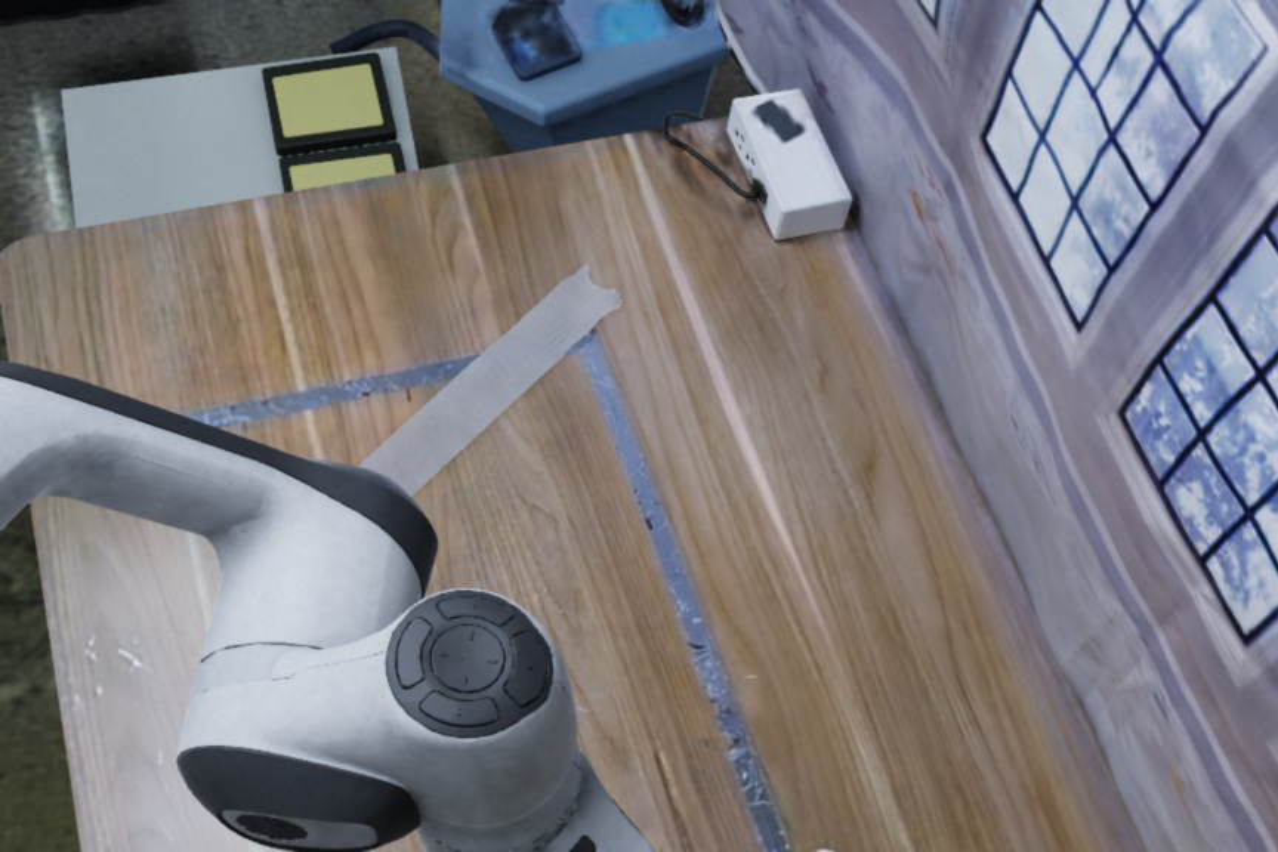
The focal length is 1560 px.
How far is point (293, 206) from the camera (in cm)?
139.0
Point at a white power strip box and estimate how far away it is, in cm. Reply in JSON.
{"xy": [768, 136], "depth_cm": 144.2}
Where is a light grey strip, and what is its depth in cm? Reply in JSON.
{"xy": [397, 457], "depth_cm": 127.6}
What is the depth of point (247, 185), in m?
2.08
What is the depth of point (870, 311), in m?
1.42
